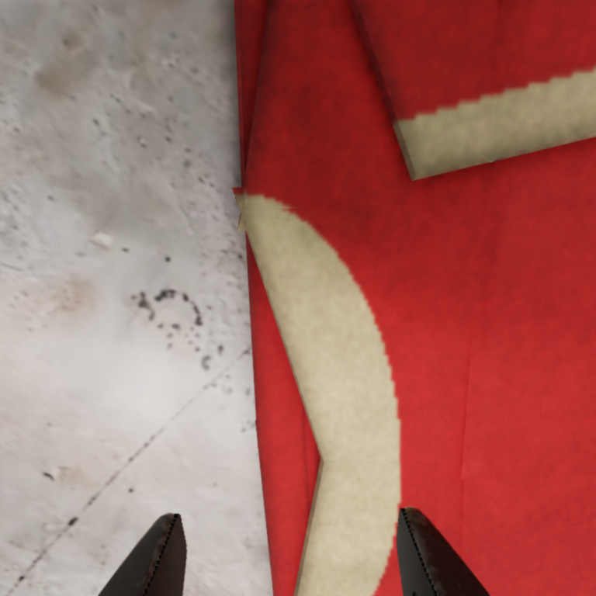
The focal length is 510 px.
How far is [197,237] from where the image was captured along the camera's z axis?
5.58 inches

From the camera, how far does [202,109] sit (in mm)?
131

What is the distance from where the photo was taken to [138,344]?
152mm

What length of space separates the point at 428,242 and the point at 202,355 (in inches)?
2.91

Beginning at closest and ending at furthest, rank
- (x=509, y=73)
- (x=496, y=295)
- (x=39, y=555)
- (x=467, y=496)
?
1. (x=509, y=73)
2. (x=496, y=295)
3. (x=467, y=496)
4. (x=39, y=555)

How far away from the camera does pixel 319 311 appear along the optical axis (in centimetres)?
13.8

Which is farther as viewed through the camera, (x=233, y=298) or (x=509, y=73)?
(x=233, y=298)

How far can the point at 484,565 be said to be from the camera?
0.160m

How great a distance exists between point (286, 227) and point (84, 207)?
0.056m

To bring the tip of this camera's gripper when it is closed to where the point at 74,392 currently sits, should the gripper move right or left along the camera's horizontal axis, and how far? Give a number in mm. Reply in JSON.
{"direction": "left", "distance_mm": 68}

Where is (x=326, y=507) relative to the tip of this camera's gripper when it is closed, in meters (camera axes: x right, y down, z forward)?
(0.010, 0.022, 0.062)

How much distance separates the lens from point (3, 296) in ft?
0.479

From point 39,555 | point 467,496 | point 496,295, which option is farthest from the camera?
point 39,555

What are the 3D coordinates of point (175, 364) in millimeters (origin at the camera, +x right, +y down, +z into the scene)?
(-37, 20, 154)

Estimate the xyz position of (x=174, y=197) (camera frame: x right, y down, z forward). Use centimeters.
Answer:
(-3.3, -2.7, 13.8)

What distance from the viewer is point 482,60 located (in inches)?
4.34

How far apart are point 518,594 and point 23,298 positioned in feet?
0.589

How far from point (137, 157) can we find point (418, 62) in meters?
0.074

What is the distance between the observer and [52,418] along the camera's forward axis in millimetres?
160

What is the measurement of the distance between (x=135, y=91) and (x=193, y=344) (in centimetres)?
7.1

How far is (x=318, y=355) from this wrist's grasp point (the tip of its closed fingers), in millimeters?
53

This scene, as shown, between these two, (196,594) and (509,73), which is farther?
(196,594)

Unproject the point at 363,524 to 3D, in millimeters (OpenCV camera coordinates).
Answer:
(21, 73, 162)

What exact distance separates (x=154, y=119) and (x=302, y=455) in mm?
108

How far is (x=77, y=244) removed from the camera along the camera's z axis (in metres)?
0.141

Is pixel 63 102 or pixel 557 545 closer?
pixel 63 102

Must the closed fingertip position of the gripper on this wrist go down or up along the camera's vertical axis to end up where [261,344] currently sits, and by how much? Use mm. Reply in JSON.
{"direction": "up", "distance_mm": 31}
